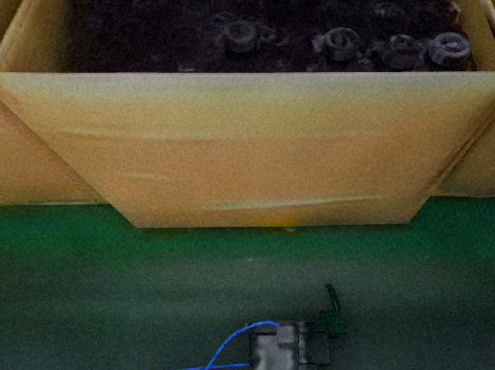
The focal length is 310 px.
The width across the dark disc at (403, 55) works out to 21 millimetres.
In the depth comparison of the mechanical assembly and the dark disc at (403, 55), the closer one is the dark disc.
